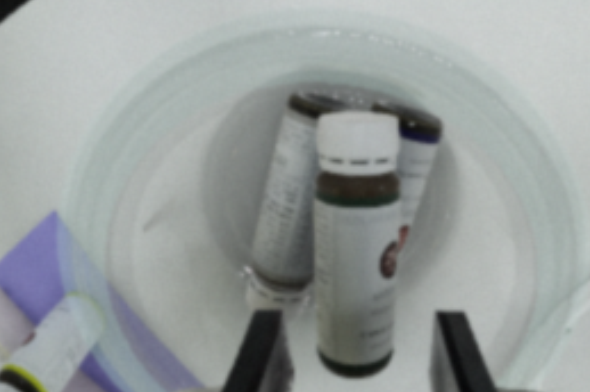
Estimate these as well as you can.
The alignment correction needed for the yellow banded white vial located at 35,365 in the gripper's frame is 12.0 centimeters to the left and 3.1 centimeters down.
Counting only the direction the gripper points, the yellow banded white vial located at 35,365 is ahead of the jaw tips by 1.1 centimeters.
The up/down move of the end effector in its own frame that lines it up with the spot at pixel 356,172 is 3.8 centimeters up.
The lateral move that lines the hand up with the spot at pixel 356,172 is 0.2 centimeters to the left.
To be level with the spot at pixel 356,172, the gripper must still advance 1.8 centimeters.
